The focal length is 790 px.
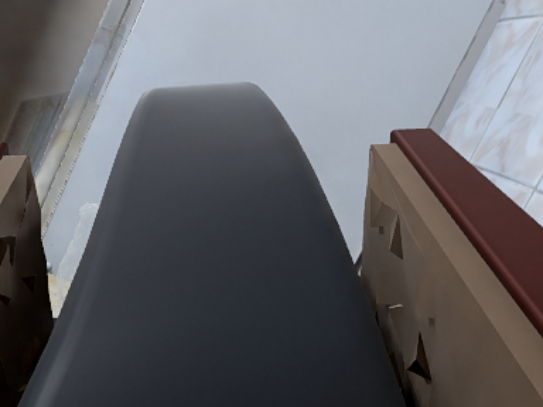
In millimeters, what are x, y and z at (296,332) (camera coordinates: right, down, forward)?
(1, 7, 45)

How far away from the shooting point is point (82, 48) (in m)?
1.768

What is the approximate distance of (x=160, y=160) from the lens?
6.9cm

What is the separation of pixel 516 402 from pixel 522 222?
0.053 feet

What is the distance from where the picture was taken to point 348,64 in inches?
46.02

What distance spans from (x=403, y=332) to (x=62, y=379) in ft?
0.082

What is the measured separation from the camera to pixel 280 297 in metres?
0.048

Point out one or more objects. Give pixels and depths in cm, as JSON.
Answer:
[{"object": "long pale slab", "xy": [86, 79], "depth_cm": 113.7}]

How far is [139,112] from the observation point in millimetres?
89

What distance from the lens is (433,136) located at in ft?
0.215

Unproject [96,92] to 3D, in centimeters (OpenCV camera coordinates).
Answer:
(-25.4, -16.1, 114.4)

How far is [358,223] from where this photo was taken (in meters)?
1.217

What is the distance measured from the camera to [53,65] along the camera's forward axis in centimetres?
176.8
